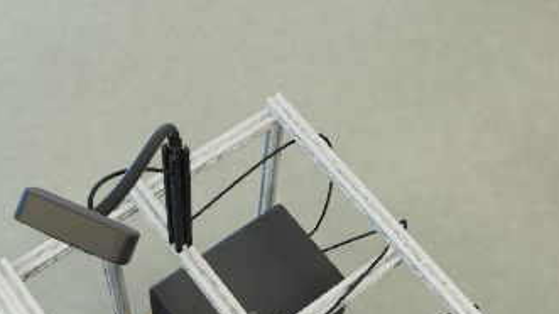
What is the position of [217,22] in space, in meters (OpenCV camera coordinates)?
(-0.134, -0.288, 1.966)

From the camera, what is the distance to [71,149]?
1.78 m

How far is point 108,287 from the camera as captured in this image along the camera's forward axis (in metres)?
1.25

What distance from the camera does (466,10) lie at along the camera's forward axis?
6.668 ft

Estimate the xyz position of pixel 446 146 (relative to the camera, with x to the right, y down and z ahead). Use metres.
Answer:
(0.337, -0.022, 1.847)

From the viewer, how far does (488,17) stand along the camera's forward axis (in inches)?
79.80

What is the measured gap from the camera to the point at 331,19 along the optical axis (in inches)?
78.46

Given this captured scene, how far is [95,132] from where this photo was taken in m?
1.80

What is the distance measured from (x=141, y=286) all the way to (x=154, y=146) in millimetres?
921

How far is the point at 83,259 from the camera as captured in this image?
1667mm

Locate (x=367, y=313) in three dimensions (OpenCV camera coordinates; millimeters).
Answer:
(158, 282, 1652)

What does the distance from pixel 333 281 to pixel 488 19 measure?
1.02 metres

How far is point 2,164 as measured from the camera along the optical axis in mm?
1755

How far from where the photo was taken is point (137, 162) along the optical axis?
0.74 metres

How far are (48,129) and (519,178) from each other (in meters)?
0.94
